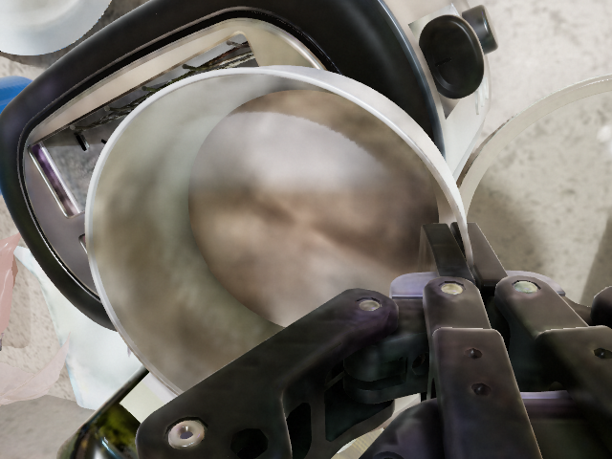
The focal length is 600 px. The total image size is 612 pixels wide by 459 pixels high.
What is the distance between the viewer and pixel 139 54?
0.26 m

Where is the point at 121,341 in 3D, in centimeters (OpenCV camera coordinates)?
(-18.8, 11.5, 61.0)

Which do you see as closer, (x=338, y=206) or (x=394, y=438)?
(x=394, y=438)

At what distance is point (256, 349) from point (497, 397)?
42mm

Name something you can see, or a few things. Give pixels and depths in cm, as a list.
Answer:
- pink sheet (14, 382): 67.3 cm

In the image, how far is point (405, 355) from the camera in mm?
123

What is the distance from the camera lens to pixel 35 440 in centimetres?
62.7

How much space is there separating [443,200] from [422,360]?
0.215ft

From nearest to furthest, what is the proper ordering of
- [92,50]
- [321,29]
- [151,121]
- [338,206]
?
[151,121], [338,206], [321,29], [92,50]

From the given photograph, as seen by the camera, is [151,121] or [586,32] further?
[586,32]

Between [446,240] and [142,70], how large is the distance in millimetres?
166

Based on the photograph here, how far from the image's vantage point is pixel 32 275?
0.62 meters

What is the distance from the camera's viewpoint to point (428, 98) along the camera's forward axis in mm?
234

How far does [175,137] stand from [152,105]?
1.42 inches

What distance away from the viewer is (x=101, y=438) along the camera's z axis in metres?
0.36

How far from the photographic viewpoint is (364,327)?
115mm

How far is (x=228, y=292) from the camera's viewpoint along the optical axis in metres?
0.22

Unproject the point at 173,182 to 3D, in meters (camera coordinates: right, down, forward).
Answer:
(-0.045, -0.016, 0.201)
